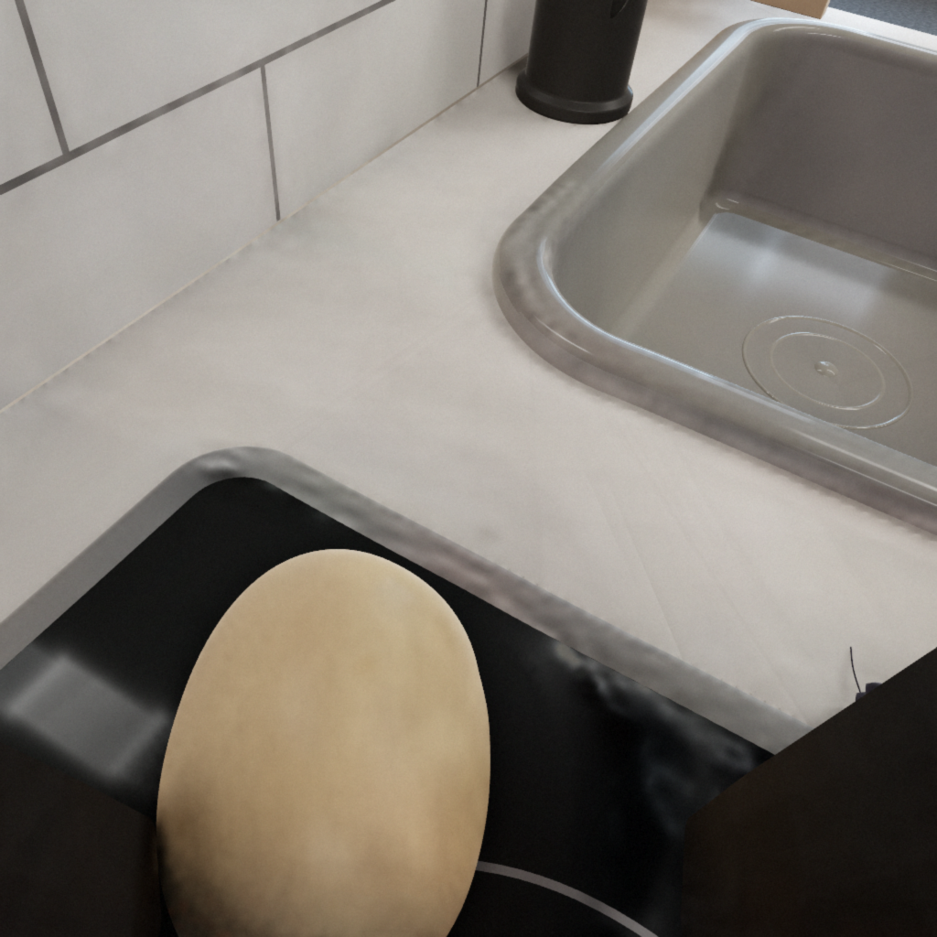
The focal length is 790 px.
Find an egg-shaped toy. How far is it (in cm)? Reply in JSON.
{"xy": [278, 770], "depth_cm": 6.7}
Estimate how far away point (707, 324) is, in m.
0.278
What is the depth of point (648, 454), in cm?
14.6
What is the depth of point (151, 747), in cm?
9.8
